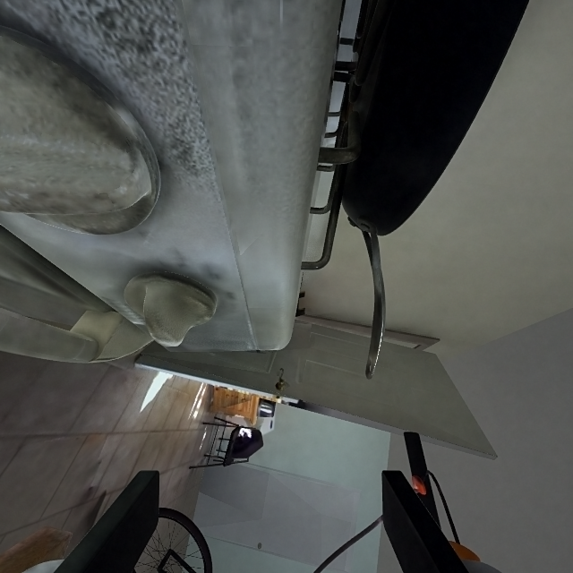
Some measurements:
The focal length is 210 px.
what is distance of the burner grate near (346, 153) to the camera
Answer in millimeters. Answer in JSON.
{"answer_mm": 118}
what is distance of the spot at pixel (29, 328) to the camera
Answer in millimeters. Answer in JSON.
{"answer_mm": 116}
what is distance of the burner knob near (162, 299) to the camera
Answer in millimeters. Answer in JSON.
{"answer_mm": 113}
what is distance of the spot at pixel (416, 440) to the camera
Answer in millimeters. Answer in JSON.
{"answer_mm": 376}
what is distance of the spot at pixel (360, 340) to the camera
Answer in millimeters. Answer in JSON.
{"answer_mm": 1734}
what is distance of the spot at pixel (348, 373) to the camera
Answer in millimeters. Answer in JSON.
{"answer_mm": 1412}
